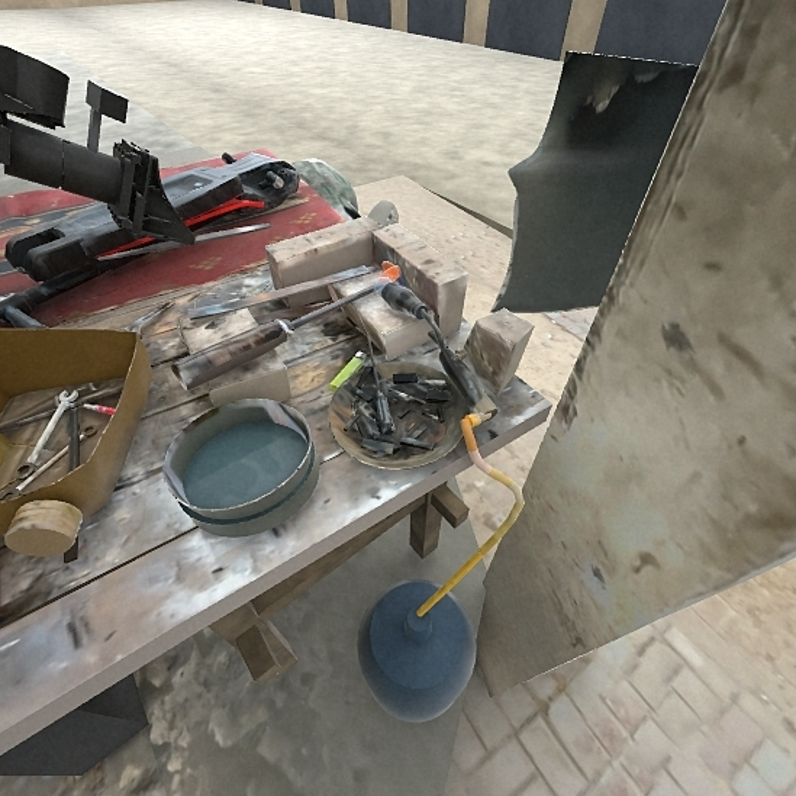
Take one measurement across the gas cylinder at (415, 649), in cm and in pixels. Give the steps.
Real size ≈ 23.0 cm
Edges: (362, 671), (473, 627)
Size in the image = √((473 − 362)² + (671 − 627)²) = 119 px
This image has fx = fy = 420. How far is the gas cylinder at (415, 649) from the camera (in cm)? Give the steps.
Depth = focal length × real size / size in the image = 420 × 23.0 / 119 = 81.2 cm
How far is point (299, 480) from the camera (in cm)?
44.2
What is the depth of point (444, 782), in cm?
89.3
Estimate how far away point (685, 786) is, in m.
1.21
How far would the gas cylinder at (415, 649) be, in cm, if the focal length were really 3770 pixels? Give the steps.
Depth = focal length × real size / size in the image = 3770 × 23.0 / 119 = 728.7 cm
